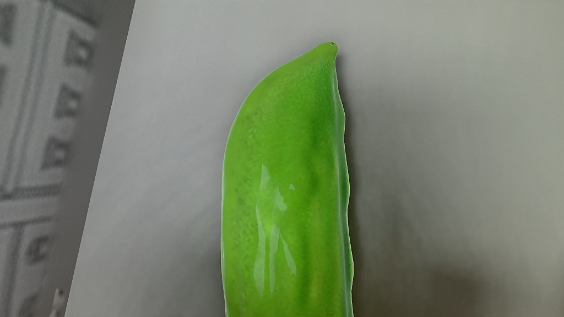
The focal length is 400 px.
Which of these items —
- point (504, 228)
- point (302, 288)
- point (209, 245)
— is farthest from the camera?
point (209, 245)

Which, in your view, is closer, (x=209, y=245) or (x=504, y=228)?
(x=504, y=228)

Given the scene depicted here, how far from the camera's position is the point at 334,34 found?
0.167 meters

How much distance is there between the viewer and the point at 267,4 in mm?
173

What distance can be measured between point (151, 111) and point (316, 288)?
0.358 ft

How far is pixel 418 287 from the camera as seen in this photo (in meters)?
0.157

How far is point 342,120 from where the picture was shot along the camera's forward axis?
0.139 meters

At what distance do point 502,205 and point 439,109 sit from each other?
0.044 metres

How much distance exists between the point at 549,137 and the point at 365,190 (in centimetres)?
7.1

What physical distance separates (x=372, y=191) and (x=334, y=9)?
7.8cm

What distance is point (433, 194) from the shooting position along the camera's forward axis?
0.157 m

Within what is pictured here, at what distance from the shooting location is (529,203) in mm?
151

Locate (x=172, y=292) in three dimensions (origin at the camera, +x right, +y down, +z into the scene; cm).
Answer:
(-4.8, 5.9, 17.5)

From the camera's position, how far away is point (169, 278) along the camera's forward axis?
6.91 inches

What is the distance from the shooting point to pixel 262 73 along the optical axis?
0.564 feet

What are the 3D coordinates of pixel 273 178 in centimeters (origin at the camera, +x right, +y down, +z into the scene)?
(-0.3, 0.6, 12.4)

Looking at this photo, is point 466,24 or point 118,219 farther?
point 118,219

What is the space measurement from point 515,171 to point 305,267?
9.2cm

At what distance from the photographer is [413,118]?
160 mm

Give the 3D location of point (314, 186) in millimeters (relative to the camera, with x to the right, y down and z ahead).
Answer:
(10, 9, 125)

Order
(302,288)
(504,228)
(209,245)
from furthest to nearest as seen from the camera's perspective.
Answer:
(209,245), (504,228), (302,288)

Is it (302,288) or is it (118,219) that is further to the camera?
(118,219)
